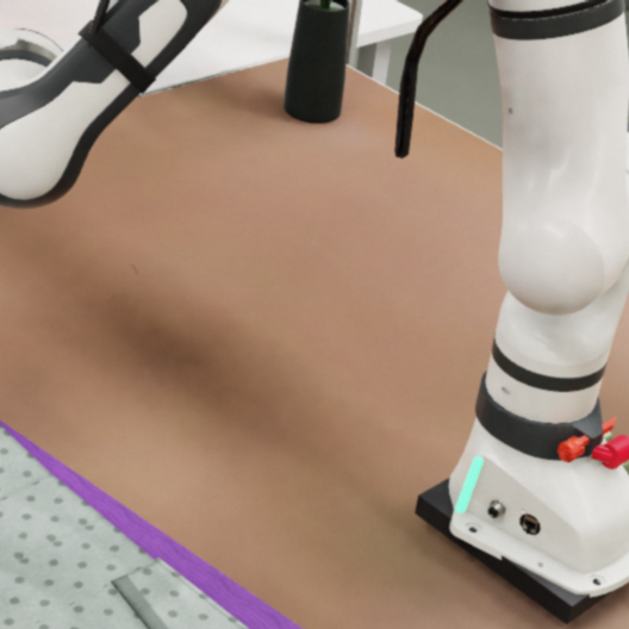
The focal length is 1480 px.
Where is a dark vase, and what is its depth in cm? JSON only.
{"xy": [323, 37], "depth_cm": 215.8}
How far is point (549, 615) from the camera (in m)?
1.463
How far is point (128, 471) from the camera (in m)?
1.547
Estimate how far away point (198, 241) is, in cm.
192.8
